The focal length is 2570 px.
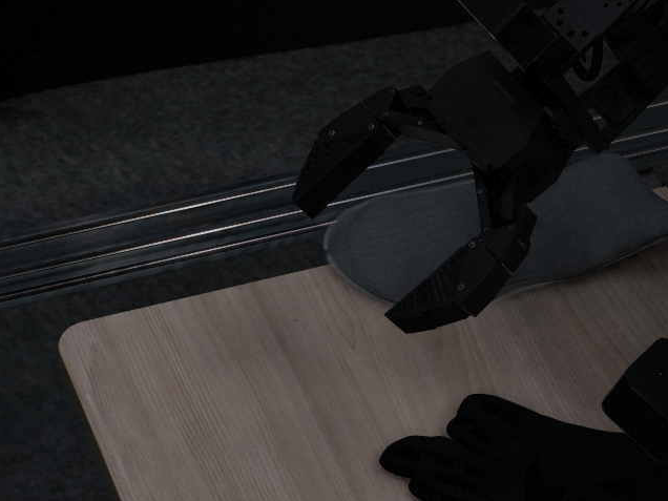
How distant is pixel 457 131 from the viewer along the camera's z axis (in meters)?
1.592

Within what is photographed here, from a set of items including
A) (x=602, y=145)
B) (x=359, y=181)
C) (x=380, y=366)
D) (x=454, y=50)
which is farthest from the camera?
(x=454, y=50)

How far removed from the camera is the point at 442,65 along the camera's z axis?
9.549 ft

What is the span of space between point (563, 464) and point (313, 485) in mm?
163

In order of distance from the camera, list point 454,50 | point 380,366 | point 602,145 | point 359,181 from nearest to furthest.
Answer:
point 602,145 → point 380,366 → point 359,181 → point 454,50

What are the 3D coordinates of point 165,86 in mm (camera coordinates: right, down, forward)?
(-187, -181, 2850)

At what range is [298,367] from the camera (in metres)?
1.736

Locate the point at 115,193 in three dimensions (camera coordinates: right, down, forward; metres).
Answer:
(-0.232, -0.060, 2.727)

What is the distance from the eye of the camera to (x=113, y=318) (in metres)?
1.753

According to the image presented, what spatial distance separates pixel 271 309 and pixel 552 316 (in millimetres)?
196

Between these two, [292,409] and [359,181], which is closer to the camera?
[292,409]

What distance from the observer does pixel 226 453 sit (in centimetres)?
167.9

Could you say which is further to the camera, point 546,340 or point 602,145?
point 546,340

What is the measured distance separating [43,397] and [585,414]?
917 millimetres

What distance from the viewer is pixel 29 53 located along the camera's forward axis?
2.792 metres

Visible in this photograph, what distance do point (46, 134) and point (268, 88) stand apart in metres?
0.256

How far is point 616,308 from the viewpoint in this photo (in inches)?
70.75

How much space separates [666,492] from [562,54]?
0.307m

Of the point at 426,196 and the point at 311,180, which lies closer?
the point at 311,180

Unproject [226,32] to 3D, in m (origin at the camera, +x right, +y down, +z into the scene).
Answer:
(-0.120, -0.243, 2.866)

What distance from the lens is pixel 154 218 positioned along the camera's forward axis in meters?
2.677

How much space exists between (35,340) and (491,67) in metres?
1.071

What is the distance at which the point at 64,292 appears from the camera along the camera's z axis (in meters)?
2.619
